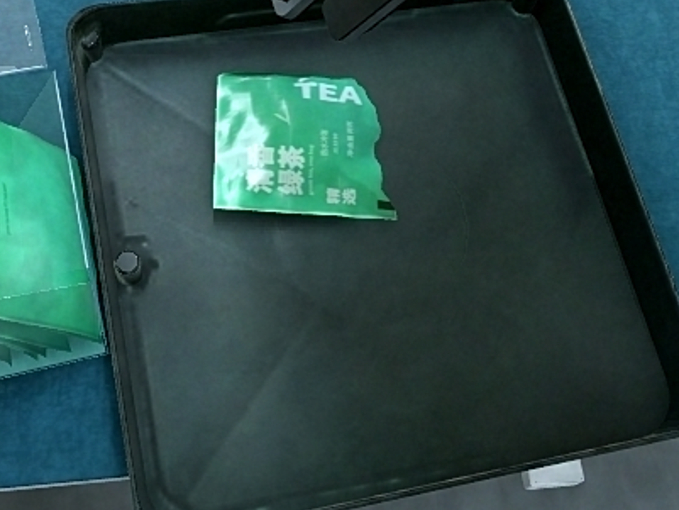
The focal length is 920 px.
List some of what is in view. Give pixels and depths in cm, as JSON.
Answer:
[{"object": "green sachet", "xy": [290, 131], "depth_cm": 48.4}]

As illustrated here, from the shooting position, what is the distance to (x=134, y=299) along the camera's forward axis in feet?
1.452

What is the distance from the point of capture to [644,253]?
0.473 m

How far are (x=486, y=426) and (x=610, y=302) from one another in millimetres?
95

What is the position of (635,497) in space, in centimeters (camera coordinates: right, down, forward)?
(37.3, 30.5, 119.5)

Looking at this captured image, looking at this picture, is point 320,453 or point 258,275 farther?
point 258,275

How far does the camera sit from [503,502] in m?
1.168

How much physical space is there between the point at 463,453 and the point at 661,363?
0.372 feet

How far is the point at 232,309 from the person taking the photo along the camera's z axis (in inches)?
17.77

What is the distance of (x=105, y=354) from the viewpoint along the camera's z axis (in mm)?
437

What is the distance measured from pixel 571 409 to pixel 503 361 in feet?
0.126

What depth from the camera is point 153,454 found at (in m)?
0.415

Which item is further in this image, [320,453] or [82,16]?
[82,16]

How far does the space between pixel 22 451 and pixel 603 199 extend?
0.320m

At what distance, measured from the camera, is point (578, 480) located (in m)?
1.162

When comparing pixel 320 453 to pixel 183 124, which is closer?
pixel 320 453

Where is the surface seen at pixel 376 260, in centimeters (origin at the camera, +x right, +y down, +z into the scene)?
(1.9, 0.3, 47.6)

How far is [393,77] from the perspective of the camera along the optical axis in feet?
1.700
